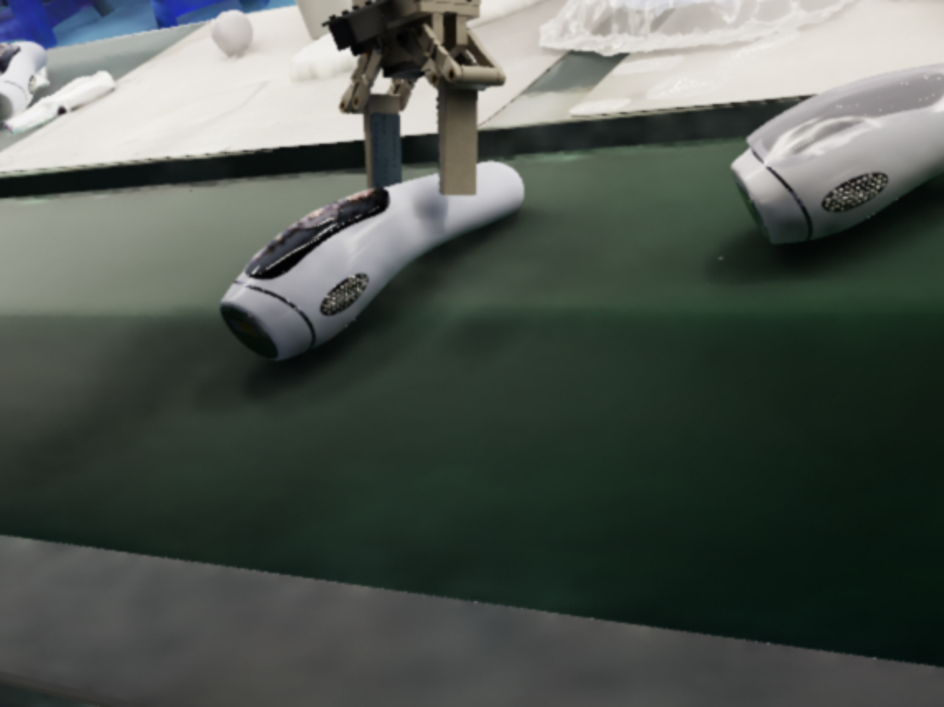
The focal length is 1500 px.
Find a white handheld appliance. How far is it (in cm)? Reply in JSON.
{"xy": [316, 301], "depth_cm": 78.1}
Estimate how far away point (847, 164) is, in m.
0.696
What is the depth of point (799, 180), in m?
0.700
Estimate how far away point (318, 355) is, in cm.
80.4
